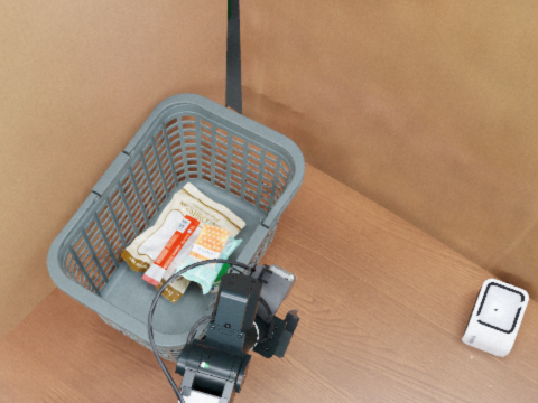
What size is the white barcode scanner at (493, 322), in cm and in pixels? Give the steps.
Physical size ≈ 13.3 cm
Edge pixels: (484, 350), (507, 283)
Size in pixels = √((507 − 484)² + (350 − 283)²) = 71 px
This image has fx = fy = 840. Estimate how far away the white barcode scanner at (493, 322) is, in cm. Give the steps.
Distance = focal length × physical size / size in pixels = 840 × 13.3 / 71 = 157.4 cm
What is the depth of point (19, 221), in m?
1.384
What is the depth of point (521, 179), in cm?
140.3
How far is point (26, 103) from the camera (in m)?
1.202
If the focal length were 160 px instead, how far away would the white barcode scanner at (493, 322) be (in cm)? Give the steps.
Distance = focal length × physical size / size in pixels = 160 × 13.3 / 71 = 30.0 cm
